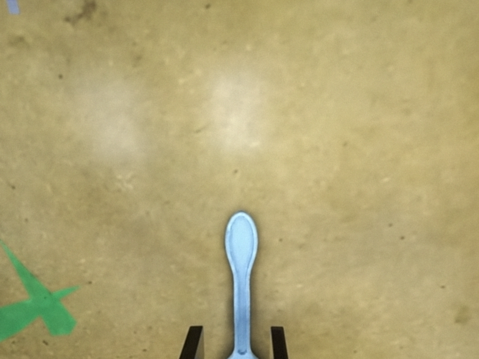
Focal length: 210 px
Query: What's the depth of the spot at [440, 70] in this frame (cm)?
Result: 11.5
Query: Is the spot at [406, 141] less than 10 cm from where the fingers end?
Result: nope
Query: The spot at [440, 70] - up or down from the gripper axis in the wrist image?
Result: up
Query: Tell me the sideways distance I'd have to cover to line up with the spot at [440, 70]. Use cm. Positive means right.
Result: 11.2
